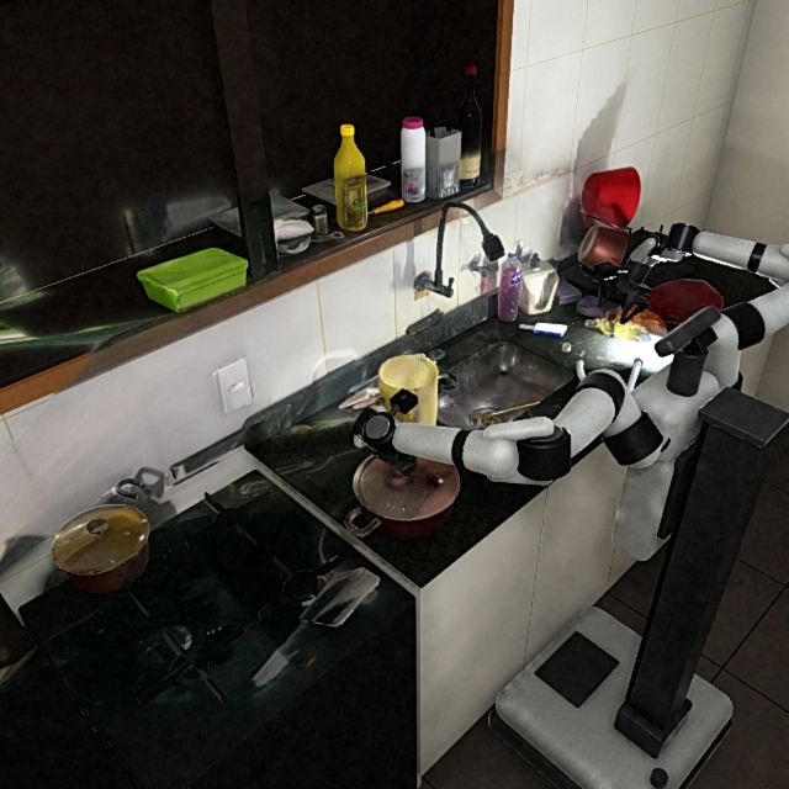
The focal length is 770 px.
Q1. teleop here, will the grey box located at (440, 144) fit between the pads at 0.048 meters open?
A1. no

Q2. Could you tell me the width of the red round container located at (609, 205)? [meters] Number only.
A2. 0.18

Q3. What is the longest measurement of the grey box located at (440, 144)? [meters] Number only.
A3. 0.20

